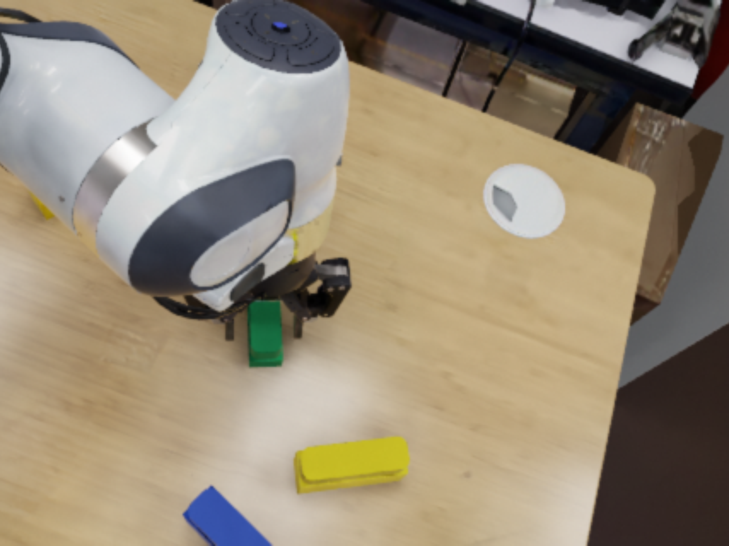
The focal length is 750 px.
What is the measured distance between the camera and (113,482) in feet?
2.124

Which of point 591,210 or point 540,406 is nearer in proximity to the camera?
point 540,406

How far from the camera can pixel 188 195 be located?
381mm

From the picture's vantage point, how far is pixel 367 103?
0.854m

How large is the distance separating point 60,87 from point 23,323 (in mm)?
357

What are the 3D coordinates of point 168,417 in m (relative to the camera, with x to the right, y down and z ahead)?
(-0.176, 0.130, 0.677)

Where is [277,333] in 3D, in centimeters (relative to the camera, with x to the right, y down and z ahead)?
(-7.9, 5.5, 68.2)

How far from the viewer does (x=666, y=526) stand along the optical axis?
149.9 centimetres

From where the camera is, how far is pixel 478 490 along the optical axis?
69.0cm

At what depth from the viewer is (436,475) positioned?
0.690m

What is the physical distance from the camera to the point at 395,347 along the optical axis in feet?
2.416

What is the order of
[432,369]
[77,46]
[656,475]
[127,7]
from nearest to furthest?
[77,46]
[432,369]
[127,7]
[656,475]

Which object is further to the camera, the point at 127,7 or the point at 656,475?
the point at 656,475

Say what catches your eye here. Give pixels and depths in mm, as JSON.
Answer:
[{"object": "yellow block", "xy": [371, 468], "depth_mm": 626}, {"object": "long blue block", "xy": [217, 526], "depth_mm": 572}, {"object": "grommet cap", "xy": [545, 210], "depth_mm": 827}, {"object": "green block", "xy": [270, 350], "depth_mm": 675}]

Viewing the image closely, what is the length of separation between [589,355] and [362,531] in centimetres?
29.2

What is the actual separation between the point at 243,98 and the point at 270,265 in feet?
0.491

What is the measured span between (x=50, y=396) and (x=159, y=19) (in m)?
0.443

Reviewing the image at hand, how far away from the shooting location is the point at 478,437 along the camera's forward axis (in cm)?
71.1
